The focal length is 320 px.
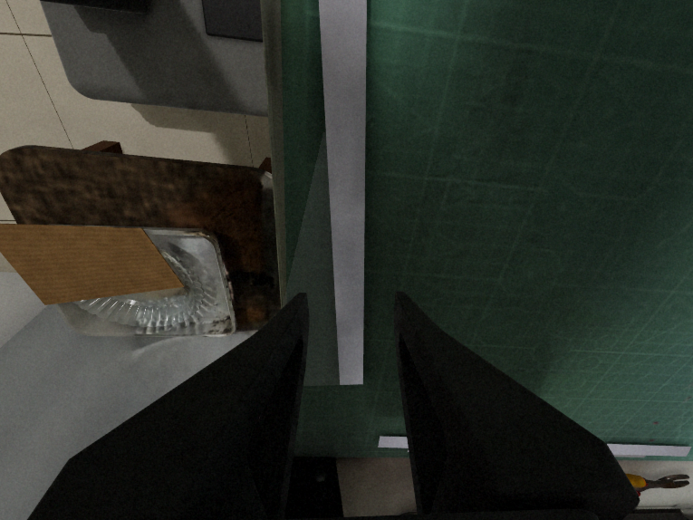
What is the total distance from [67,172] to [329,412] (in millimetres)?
744

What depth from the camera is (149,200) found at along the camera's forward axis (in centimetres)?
70.0

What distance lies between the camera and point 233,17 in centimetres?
56.3

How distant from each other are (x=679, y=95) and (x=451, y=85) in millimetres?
87

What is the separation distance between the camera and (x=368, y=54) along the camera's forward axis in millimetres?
107

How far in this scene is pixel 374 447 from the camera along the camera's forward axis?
26.1 cm

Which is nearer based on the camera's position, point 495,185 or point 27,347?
point 495,185

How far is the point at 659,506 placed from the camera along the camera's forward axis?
0.346 m

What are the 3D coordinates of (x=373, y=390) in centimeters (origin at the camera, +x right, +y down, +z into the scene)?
(1.9, 8.7, 21.7)

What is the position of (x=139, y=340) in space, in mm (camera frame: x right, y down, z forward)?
(-548, 213, 916)

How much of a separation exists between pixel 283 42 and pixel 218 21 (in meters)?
0.610

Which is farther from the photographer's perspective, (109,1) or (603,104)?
(109,1)

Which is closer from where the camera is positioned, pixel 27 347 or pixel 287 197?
pixel 287 197

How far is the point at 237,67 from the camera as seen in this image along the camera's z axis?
61.3cm

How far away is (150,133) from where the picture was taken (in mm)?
876

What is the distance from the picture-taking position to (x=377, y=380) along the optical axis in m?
0.211

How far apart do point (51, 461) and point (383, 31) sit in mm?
927
